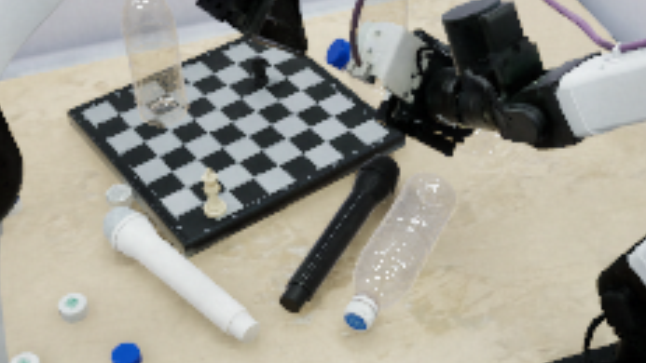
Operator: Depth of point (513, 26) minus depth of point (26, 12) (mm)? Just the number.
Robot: 209
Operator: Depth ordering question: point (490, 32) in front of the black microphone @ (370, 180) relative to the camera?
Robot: yes
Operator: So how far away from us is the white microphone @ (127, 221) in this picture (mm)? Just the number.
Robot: 1097
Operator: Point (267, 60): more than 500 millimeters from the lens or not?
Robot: yes
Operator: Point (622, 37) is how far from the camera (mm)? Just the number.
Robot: 1451
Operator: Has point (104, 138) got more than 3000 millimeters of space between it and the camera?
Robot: no
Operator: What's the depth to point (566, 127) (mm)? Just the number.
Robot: 818
